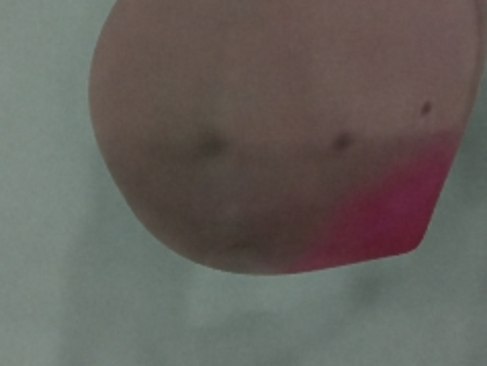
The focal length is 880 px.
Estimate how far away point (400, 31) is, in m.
0.110
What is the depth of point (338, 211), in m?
0.117
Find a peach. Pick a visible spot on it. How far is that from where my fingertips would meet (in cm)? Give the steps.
Where the fingertips would meet: at (285, 241), depth ≈ 11.8 cm
Peach: at (287, 129), depth ≈ 10.9 cm
Forward = object depth - fingertip depth = 10.9 - 11.8 = -0.9 cm
Right of the fingertips ≈ 0.0 cm
Down from the fingertips ≈ -1.5 cm
Straight-line distance = √(forward² + right² + down²) = √((-0.9)² + 0.0² + (-1.5)²) = 1.7 cm
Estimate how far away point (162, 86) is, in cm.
11.2
